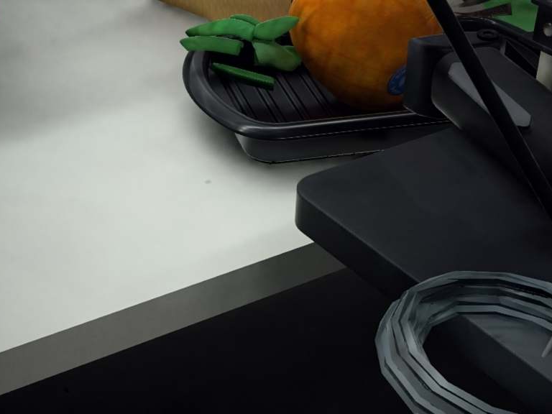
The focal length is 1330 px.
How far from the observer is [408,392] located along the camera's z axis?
19.66 inches

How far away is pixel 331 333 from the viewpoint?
1.94 metres

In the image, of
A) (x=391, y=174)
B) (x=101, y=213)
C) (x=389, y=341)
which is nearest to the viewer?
(x=389, y=341)

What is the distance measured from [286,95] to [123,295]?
9.72 inches

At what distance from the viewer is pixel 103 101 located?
87.8 centimetres

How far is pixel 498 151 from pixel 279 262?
149mm

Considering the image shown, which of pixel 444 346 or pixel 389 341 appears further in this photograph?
pixel 444 346

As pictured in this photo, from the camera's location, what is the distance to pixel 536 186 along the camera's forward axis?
0.36 metres

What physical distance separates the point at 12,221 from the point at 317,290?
1302 mm

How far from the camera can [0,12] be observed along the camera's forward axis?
0.99 m

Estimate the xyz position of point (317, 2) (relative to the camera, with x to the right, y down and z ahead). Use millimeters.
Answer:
(26, -127, 822)

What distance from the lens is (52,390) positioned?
71.11 inches

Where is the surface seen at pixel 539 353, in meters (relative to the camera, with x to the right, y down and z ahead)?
(0.106, 0.059, 0.533)

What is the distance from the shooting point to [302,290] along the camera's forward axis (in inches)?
79.85

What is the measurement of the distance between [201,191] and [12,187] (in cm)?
11.1

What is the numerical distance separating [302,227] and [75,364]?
0.14 meters

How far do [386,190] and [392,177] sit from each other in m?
0.01

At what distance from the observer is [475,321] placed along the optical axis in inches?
21.62

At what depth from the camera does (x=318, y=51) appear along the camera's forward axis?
82.6 cm

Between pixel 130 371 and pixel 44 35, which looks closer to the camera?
pixel 44 35

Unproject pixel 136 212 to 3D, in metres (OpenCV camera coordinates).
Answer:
(-0.080, 0.003, 0.763)

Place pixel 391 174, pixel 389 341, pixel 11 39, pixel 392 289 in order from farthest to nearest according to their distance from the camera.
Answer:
pixel 11 39
pixel 391 174
pixel 392 289
pixel 389 341

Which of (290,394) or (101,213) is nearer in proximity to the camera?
(101,213)
